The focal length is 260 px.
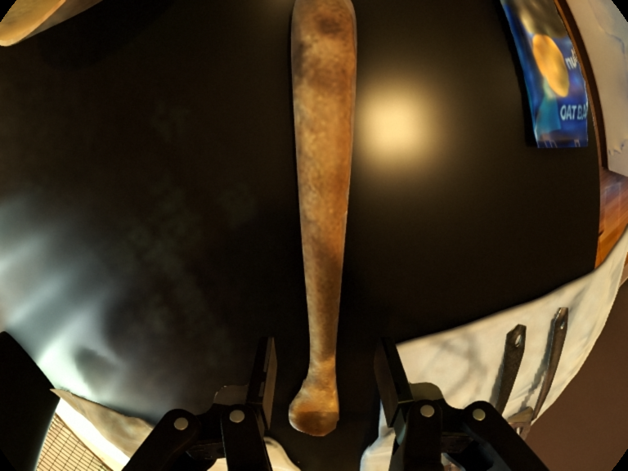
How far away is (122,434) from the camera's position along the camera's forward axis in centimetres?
21.4

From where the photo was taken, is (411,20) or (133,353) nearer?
(411,20)

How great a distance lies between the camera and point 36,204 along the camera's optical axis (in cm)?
11.6

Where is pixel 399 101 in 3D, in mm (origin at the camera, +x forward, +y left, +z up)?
(100, -37, 59)

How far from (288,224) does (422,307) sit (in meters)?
0.090

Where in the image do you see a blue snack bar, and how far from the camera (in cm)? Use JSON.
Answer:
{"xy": [561, 106], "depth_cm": 8.0}

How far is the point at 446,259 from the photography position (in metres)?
0.128

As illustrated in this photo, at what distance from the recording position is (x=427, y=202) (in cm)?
11.7

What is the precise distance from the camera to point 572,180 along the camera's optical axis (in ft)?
0.353

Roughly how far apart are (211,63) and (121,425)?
40.2 centimetres

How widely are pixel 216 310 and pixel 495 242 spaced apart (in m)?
0.165

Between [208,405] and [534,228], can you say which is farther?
[208,405]

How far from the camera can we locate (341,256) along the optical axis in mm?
121

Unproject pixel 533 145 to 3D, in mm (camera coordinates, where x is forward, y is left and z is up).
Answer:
(103, -122, 50)

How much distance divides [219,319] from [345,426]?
15.4 centimetres

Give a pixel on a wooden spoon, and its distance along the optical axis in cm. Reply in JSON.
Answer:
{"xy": [311, 32], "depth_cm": 8.1}

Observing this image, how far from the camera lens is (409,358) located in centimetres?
14.2

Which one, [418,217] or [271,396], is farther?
[418,217]

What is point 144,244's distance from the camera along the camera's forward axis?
126 mm
